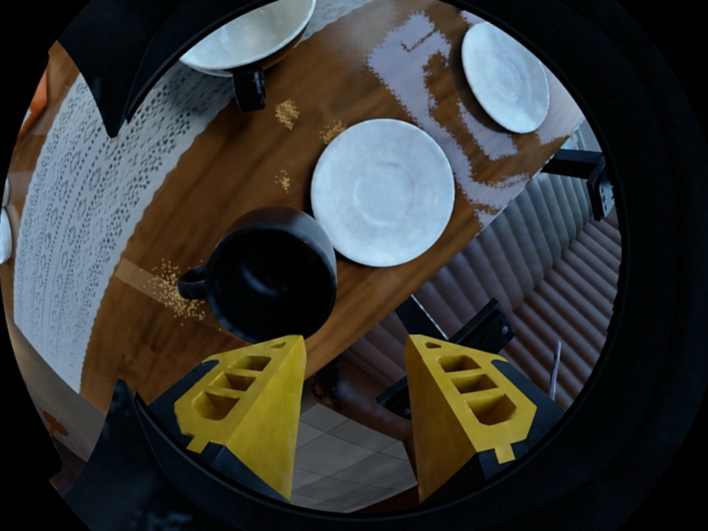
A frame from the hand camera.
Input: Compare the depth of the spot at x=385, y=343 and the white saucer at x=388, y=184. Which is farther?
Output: The spot at x=385, y=343.
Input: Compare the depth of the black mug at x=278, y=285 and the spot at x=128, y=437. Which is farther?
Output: The black mug at x=278, y=285.
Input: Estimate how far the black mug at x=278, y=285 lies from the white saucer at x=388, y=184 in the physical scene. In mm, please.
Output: 133 mm.
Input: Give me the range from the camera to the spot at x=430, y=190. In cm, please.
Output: 22.2 cm.
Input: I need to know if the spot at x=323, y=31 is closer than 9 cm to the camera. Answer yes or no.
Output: No.
